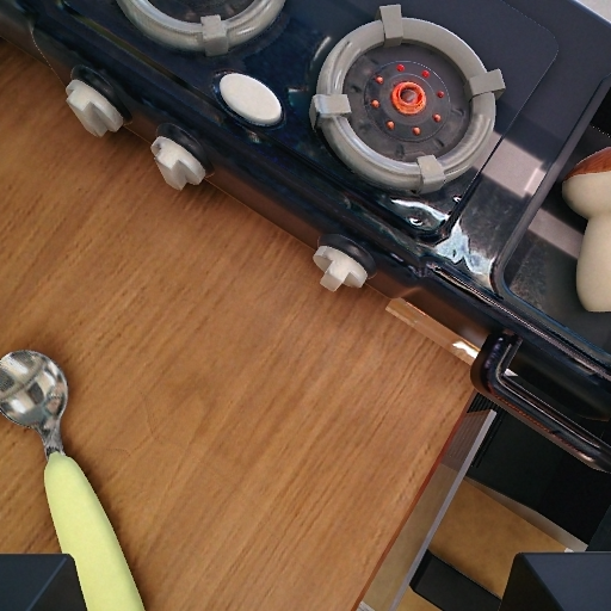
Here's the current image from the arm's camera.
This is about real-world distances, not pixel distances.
**Question:** How far do you reckon the point at 526,363 is from the point at 597,181? Reply in plain English.
**Answer:** Looks like 90 millimeters.

**Question:** Work out how far the point at 80,178 is from the camera's viewpoint. Reply in plain English.
**Answer:** The depth is 236 millimeters.

**Question:** Camera distance of the point at 526,363? Reply in plain English.
**Answer:** That's 215 millimeters.

**Question:** Next, the distance between the point at 45,84 and the point at 80,178. Reply in plain English.
**Answer:** Roughly 56 millimeters in a straight line.

